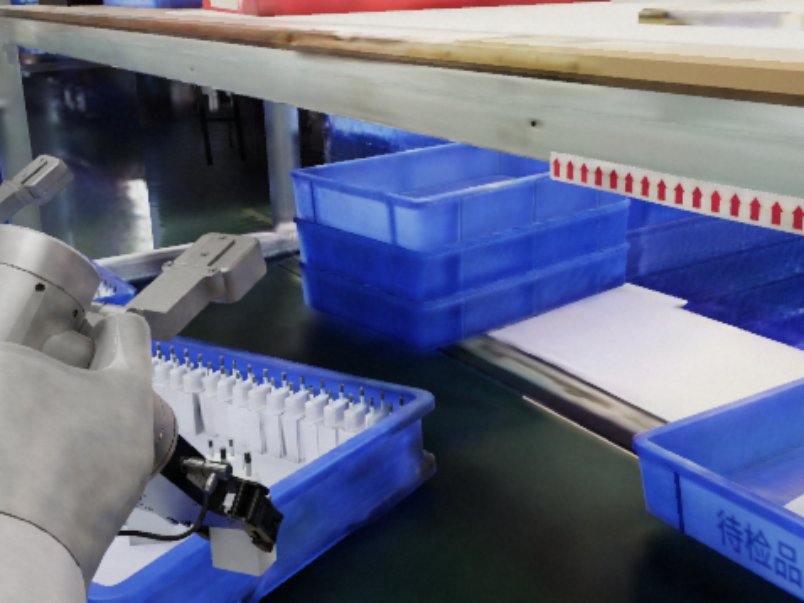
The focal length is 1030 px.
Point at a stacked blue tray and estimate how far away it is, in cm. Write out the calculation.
Location: (578, 231)
Opposite edges: (302, 261), (620, 245)
Apparent size = sqrt((620 - 302)^2 + (261 - 245)^2) = 318 px
True size ≈ 48.5 cm
Distance from the camera = focal length * true size / apparent size = 1030 * 48.5 / 318 = 157.1 cm
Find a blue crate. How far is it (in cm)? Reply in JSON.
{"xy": [740, 497], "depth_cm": 82.3}
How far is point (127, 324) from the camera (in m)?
0.468
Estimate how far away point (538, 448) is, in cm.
110.2
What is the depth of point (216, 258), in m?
0.603
